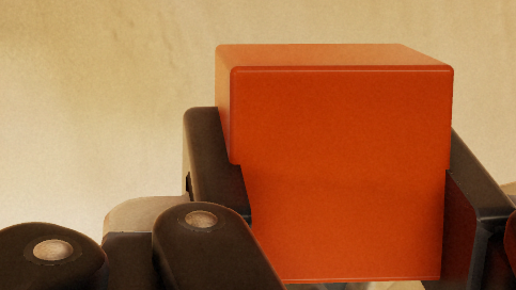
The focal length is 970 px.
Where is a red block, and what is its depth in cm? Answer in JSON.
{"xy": [357, 212], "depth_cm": 14.1}
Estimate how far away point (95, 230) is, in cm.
34.0
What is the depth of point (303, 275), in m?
0.142
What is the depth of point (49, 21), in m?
0.315
